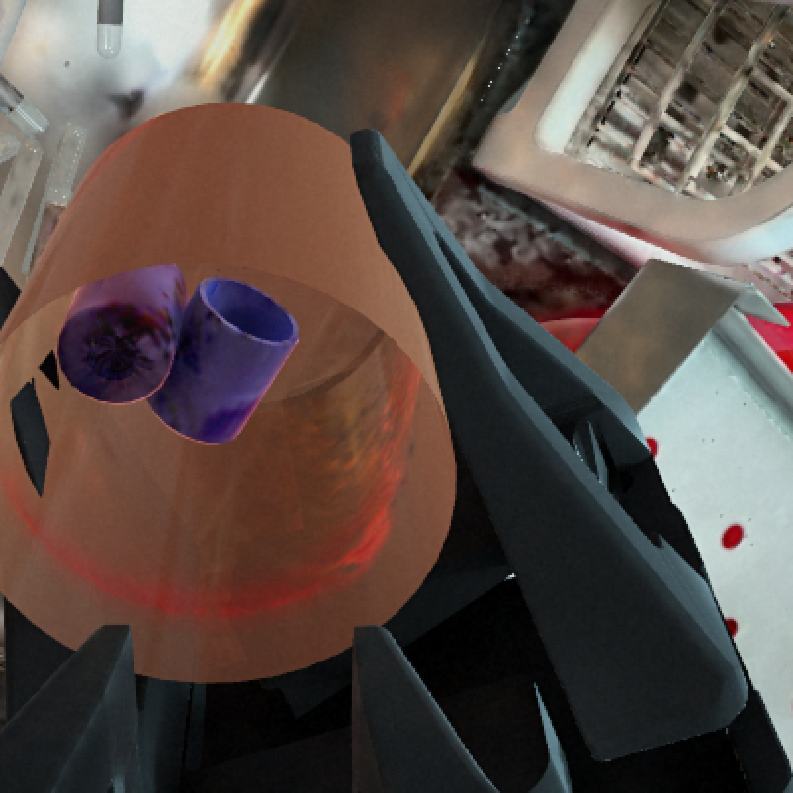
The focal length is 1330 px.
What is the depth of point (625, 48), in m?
0.496
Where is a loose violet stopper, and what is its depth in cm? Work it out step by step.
Position in the image: (236, 351)
Endpoints: (173, 430), (262, 290)
Span in pixels = sqrt((262 - 173)^2 + (430 - 290)^2) = 166 px
Real span ≈ 2.4 cm
Depth = focal length * real span / span in pixels = 1330 * 2.4 / 166 = 19.2 cm
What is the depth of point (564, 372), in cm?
19.6
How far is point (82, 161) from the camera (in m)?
0.656
